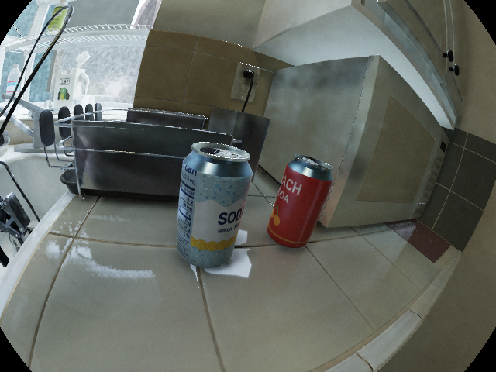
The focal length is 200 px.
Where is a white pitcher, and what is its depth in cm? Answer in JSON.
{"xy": [71, 87], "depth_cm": 50.2}
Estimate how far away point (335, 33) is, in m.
0.253
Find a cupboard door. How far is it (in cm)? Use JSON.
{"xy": [450, 95], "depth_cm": 26.2}
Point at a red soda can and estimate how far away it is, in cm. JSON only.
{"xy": [297, 179], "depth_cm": 22.6}
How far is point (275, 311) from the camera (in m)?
0.160
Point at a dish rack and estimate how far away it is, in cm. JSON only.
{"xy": [111, 152], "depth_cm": 21.3}
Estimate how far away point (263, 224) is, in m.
0.310
